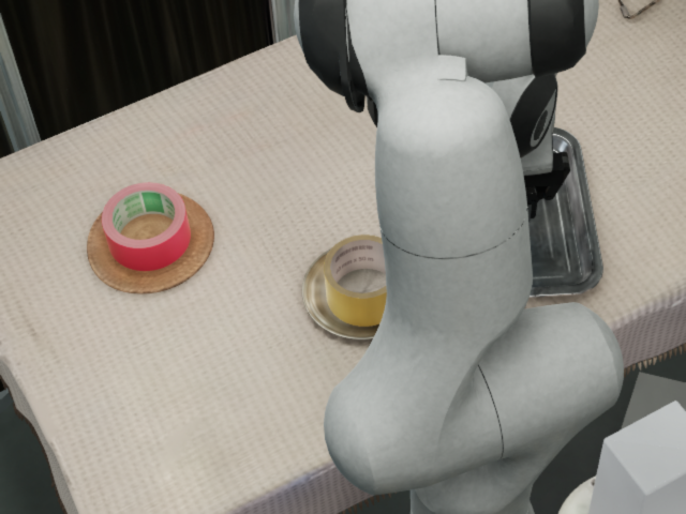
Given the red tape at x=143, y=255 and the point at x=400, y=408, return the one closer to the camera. point at x=400, y=408
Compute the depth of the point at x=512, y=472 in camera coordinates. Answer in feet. 3.9
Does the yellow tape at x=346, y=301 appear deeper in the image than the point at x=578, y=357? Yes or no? yes
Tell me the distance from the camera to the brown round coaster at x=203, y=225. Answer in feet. 5.6
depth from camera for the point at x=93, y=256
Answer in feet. 5.5
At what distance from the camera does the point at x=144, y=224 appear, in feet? 5.6
